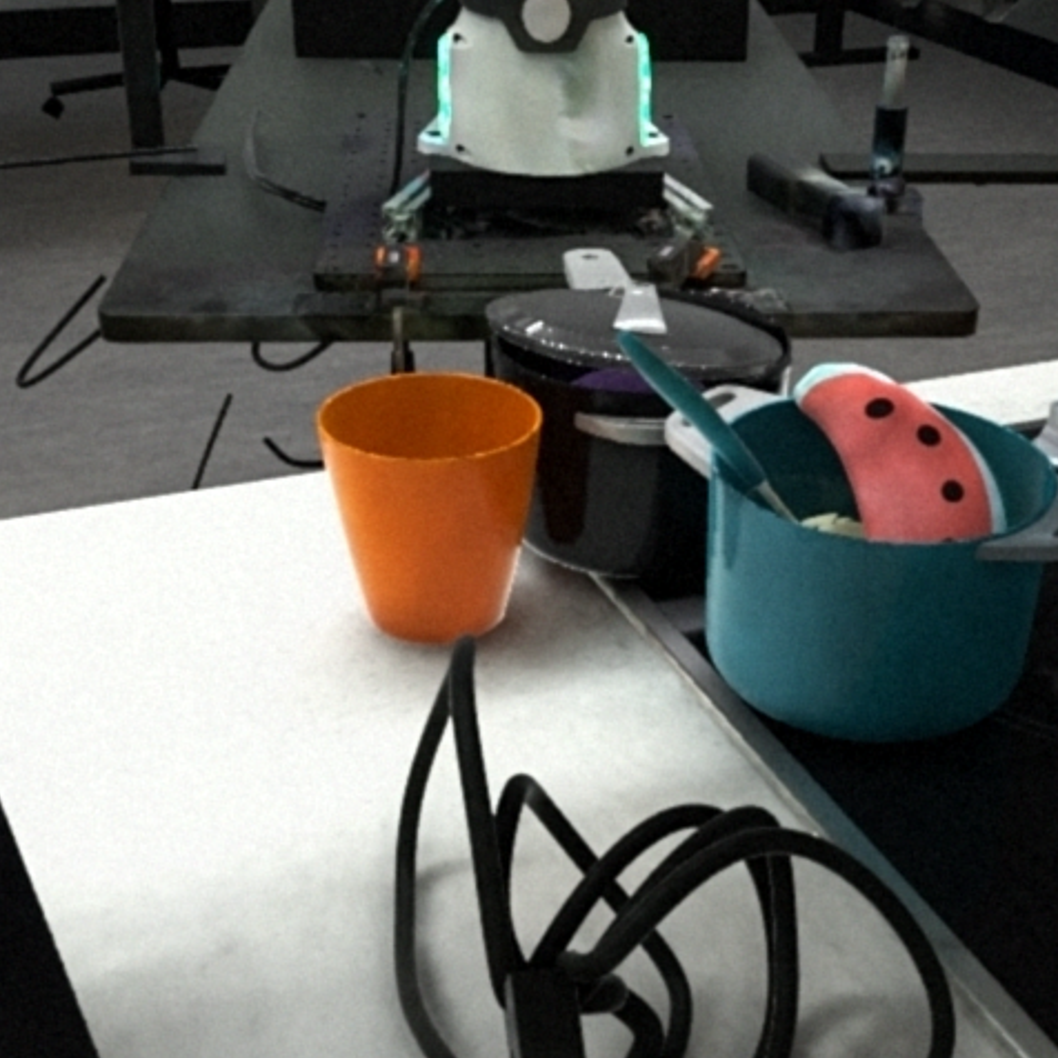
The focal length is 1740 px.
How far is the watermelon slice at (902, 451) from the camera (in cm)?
59.5
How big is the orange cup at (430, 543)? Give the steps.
Real size ~ 10.1 cm
Edges: (430, 373), (430, 644)
Size in pixels = 644 - 373 = 271 px
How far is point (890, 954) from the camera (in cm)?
48.7
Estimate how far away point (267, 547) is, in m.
0.685
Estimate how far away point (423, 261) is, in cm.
122.6
